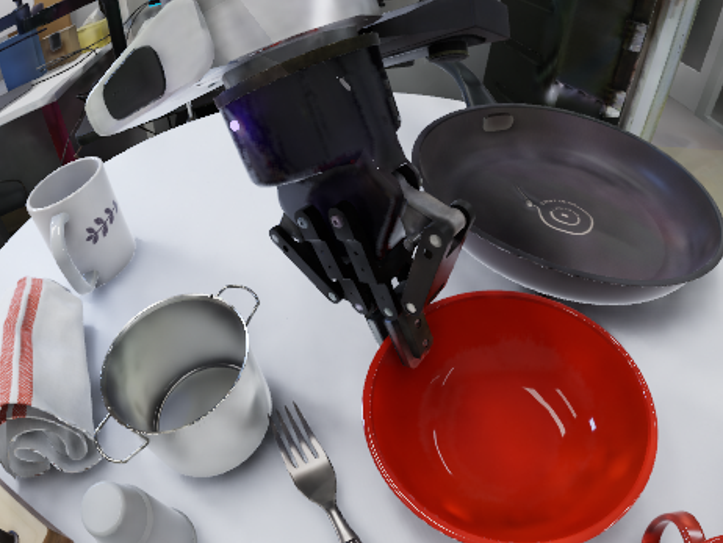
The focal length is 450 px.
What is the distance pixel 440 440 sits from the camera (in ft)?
0.813

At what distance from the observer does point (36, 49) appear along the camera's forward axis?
109.2 cm

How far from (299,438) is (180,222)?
0.919ft

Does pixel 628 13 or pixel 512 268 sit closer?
pixel 512 268

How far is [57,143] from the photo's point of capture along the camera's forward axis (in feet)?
3.491

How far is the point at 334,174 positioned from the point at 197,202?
319 mm

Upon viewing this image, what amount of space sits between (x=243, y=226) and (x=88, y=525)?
1.009ft

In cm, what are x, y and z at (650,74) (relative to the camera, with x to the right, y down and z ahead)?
(101.4, -78.6, 130.2)

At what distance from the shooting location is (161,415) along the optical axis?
27.9 centimetres

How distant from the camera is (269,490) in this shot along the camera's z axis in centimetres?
23.9

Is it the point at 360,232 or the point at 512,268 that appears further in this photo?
the point at 512,268

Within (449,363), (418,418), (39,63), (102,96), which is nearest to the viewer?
(102,96)

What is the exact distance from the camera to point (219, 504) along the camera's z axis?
23.3 centimetres

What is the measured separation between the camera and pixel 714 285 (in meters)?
0.340

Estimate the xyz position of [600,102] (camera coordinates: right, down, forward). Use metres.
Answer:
(0.845, -0.664, 1.412)

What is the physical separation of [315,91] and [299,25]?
26mm

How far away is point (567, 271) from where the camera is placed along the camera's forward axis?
275 mm
